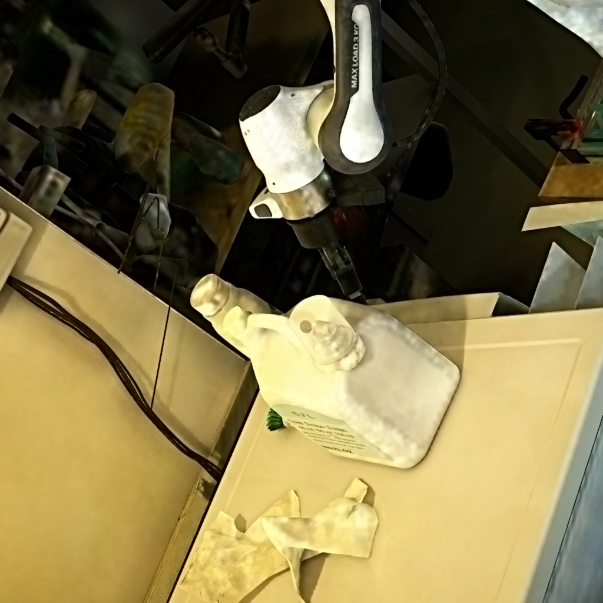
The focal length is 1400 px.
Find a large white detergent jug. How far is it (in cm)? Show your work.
Location: (380, 393)
Endpoints: (248, 316), (437, 429)
Size in pixels = √((437 − 248)² + (429 − 316)²) = 220 px
True size ≈ 29.8 cm
Distance = focal length × true size ÷ size in pixels = 1400 × 29.8 ÷ 220 = 189.6 cm
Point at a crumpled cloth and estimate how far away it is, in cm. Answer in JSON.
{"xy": [346, 519], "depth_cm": 188.9}
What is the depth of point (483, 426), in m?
1.856
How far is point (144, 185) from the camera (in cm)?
279.5
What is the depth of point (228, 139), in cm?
301.8
